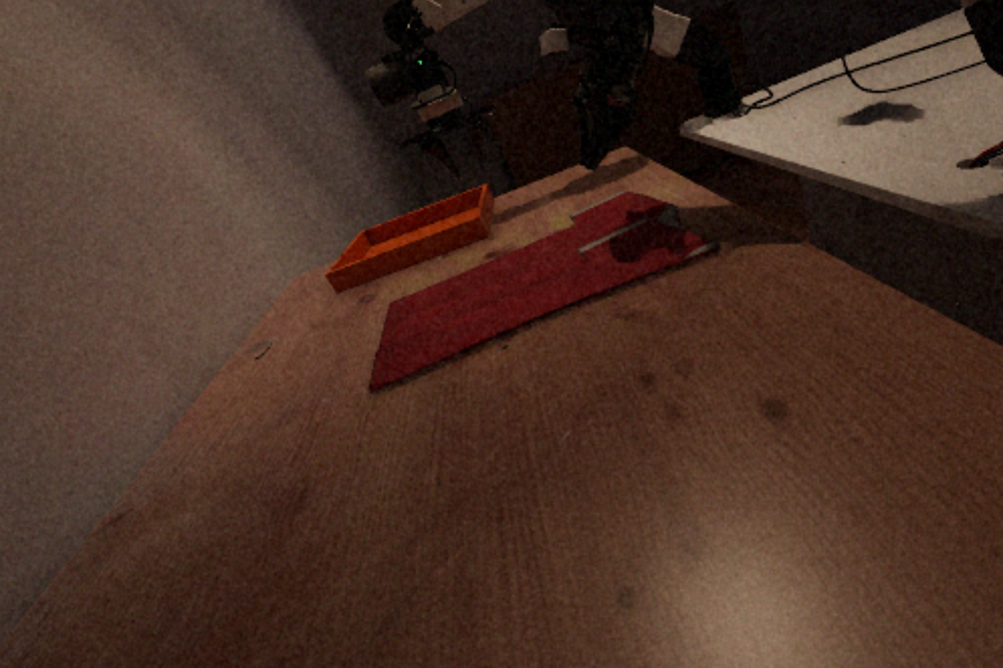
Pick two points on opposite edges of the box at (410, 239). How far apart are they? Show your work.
True span ~ 30.3 cm
Endpoints: (327, 271), (494, 208)
Apparent span = sqrt((494 - 327)**2 + (271 - 208)**2) = 178 px
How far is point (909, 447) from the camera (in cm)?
27.8
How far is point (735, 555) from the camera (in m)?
0.260
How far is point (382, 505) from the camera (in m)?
0.381
